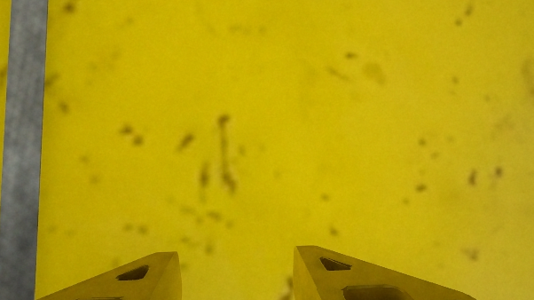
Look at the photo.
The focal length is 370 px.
[request] What's the forward offset of point [38, 136] from the fingertips along the tool axis? I need it in cm. Round it. Answer in a sentence.
[reply] In the pointing direction, the distance still to close between the jaws and point [38, 136] is 5cm.
[request] What's the forward offset of the flat grey blade @ [27, 169] from the fingertips along the tool axis? I need it in cm. Round it. Answer in a sentence.
[reply] In the pointing direction, the distance still to close between the jaws and the flat grey blade @ [27, 169] is 5cm.
[request] What's the forward offset of point [22, 241] from the fingertips along the tool axis? I need it in cm. Round it. Answer in a sentence.
[reply] In the pointing direction, the distance still to close between the jaws and point [22, 241] is 4cm.
[request] Which way must you shift to be aligned with the flat grey blade @ [27, 169]: left or right? Answer in a sentence.
[reply] Measured against the claw, the flat grey blade @ [27, 169] lies left.
[request] How far must I translate sideways so my jaws align with point [22, 241]? I need it in cm. Round it. Answer in a sentence.
[reply] The left/right displacement of point [22, 241] relative to the tool tip is 7cm left.
